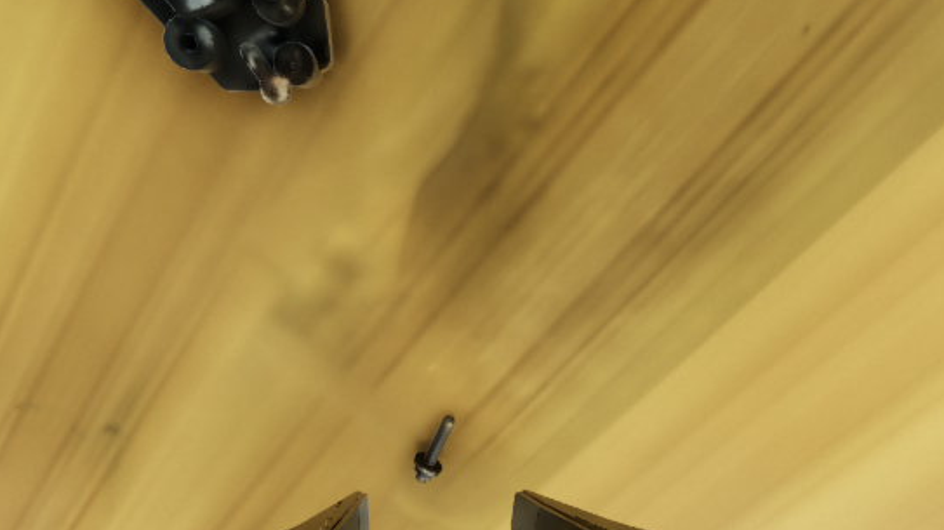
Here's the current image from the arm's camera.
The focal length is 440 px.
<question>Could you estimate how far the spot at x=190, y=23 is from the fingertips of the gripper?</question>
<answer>roughly 4.4 inches</answer>
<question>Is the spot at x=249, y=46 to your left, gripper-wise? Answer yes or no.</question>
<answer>yes</answer>
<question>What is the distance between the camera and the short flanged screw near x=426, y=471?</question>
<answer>roughly 5.9 inches</answer>
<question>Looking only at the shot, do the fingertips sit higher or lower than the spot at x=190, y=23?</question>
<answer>lower</answer>
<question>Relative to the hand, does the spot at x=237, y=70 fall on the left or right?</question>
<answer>left</answer>
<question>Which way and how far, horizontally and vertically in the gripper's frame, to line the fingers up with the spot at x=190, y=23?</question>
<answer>2.1 inches left, then 3.7 inches up</answer>
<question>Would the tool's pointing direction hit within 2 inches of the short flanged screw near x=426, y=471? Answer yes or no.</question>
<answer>yes</answer>
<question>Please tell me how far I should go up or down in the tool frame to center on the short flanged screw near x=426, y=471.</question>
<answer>1.5 inches down</answer>
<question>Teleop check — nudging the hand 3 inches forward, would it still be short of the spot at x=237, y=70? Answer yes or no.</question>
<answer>no</answer>
